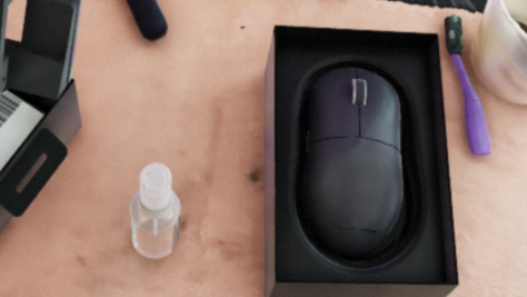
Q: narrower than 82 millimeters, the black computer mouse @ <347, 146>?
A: yes
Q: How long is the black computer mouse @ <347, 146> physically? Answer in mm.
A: 124
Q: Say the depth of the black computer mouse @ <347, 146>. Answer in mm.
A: 626
